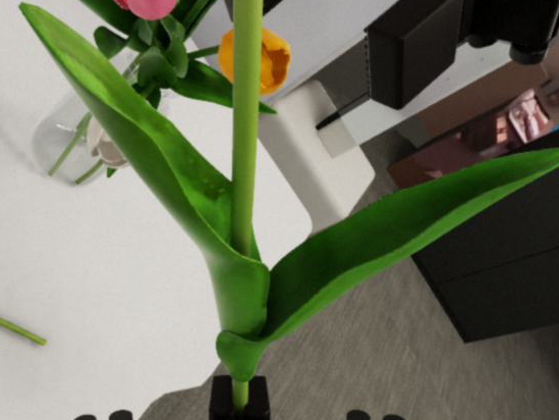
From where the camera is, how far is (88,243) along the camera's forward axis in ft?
1.50

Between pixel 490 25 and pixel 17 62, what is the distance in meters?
0.50

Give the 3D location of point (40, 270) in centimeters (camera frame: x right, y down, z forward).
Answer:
(-21.5, 5.5, 40.8)

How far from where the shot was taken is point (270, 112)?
324 millimetres

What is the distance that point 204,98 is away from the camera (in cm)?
32.6

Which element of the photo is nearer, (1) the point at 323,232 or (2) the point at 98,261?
(1) the point at 323,232

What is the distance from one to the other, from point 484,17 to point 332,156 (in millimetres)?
1876

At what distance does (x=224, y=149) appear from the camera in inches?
27.17

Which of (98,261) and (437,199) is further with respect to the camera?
(98,261)

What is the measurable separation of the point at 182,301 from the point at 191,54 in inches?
11.83

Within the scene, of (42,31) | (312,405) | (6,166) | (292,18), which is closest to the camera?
(42,31)

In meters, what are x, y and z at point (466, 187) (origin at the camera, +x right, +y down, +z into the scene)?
(0.035, -0.004, 0.093)

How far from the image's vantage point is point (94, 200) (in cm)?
48.1

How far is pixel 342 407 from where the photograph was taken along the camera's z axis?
1876mm

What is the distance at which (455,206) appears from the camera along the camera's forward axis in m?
0.10

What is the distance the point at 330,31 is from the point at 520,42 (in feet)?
2.21

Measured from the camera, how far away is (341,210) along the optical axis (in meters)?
1.89

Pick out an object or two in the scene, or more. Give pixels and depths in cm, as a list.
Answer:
- tulip (203,198): 9.3 cm
